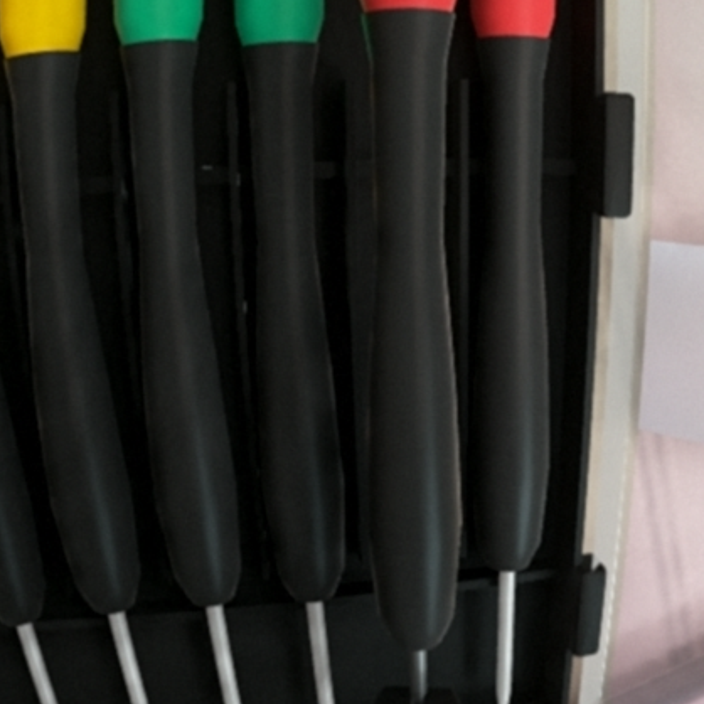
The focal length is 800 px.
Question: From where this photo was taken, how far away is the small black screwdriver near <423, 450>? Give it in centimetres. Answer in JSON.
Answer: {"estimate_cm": 8.2}

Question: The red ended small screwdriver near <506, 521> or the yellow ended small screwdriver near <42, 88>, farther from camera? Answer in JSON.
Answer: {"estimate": "red ended small screwdriver"}

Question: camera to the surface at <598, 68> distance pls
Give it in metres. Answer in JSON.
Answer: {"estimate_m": 0.091}

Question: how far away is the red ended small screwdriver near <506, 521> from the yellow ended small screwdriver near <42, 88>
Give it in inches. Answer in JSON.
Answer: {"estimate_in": 3.1}

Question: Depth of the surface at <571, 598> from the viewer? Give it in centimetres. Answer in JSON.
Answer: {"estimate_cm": 11.1}

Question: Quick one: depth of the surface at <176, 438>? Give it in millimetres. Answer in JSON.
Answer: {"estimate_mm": 94}

